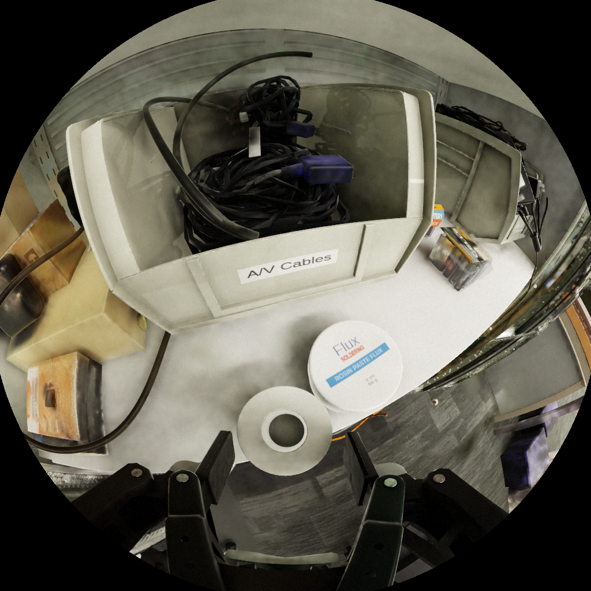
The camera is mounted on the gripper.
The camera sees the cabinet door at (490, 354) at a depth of 48.5 centimeters.
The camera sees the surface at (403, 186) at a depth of 11.5 centimeters.
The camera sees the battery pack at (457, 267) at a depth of 18.8 centimeters.
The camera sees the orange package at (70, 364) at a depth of 10.3 centimeters.
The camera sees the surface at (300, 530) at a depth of 60.0 centimeters.
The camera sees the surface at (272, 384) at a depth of 14.7 centimeters.
